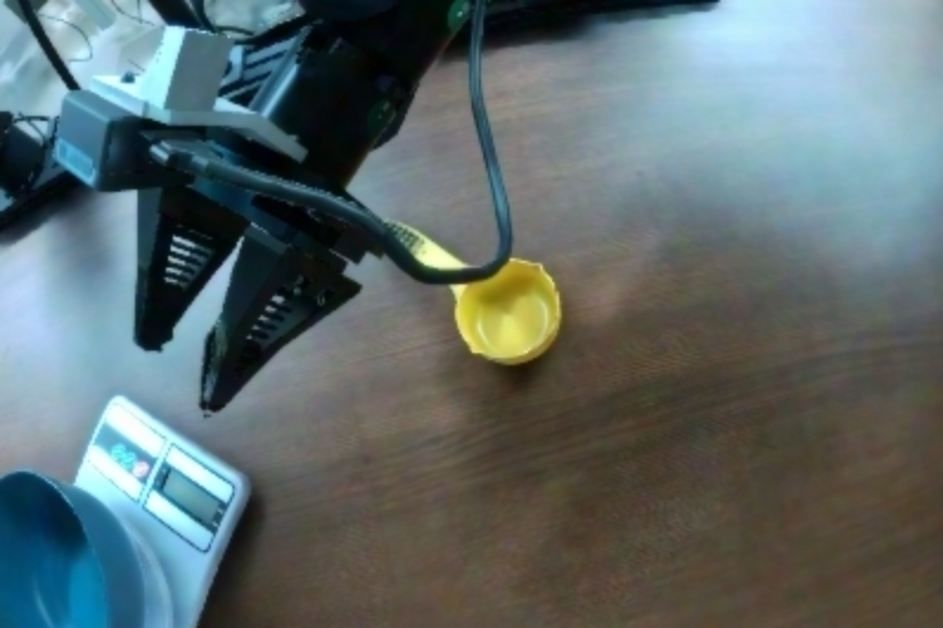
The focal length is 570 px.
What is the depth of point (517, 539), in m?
0.35
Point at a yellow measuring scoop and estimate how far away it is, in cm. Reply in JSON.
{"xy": [498, 306], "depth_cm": 37.3}
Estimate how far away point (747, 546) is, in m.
0.34
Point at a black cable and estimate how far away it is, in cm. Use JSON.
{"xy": [72, 84], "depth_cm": 20.0}
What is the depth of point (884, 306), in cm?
35.5
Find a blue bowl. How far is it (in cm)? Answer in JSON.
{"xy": [58, 617], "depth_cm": 32.0}
